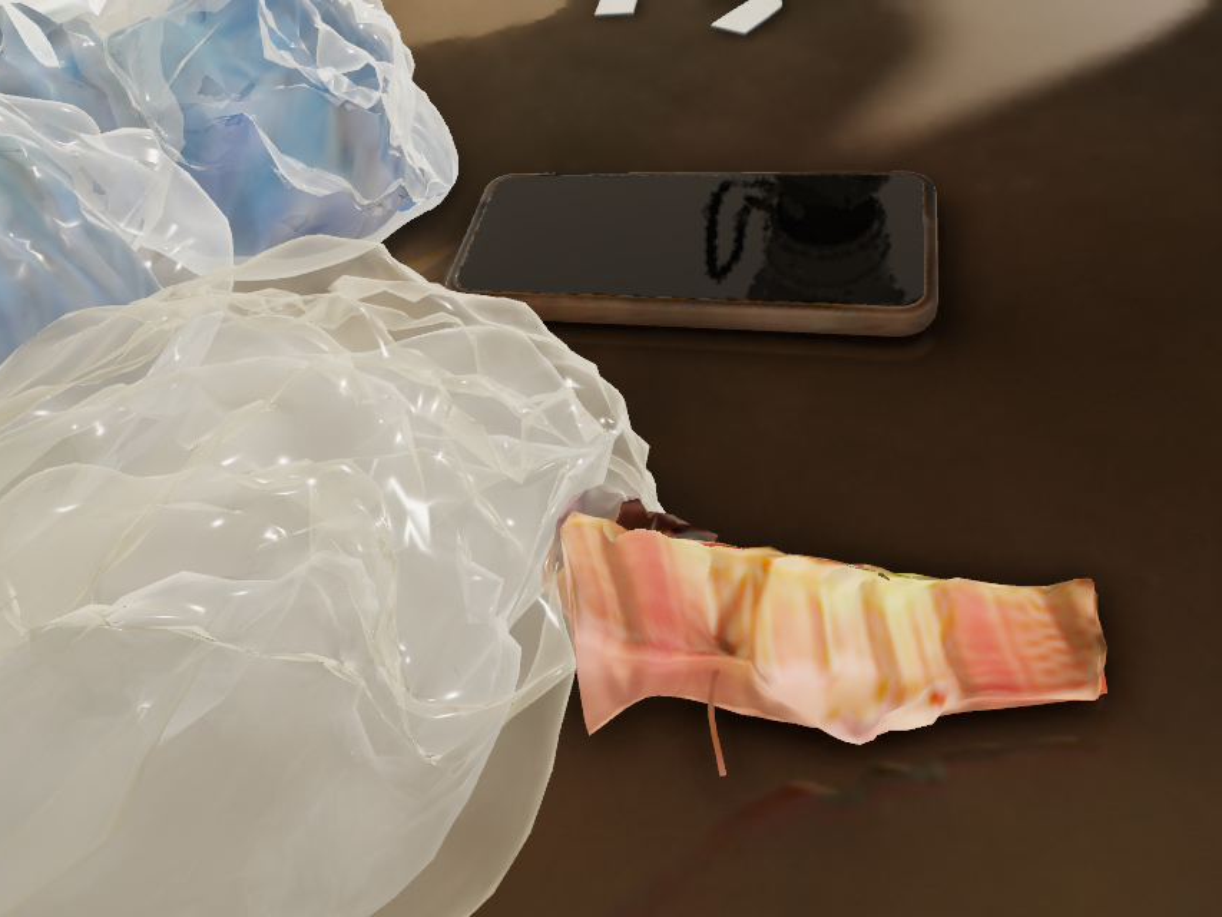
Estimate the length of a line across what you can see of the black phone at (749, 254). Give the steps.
Physical span ≈ 16.4 cm
Endpoints: (456, 254), (937, 254)
Span in pixels = 937 - 456 = 481 px
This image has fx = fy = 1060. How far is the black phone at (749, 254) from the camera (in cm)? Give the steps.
Distance = focal length × physical span / span in pixels = 1060 × 16.4 / 481 = 36.1 cm
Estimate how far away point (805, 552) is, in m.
0.28
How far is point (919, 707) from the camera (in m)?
0.24
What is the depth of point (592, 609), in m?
0.22
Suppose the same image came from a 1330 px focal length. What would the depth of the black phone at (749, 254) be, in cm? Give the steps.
Distance = focal length × physical span / span in pixels = 1330 × 16.4 / 481 = 45.3 cm
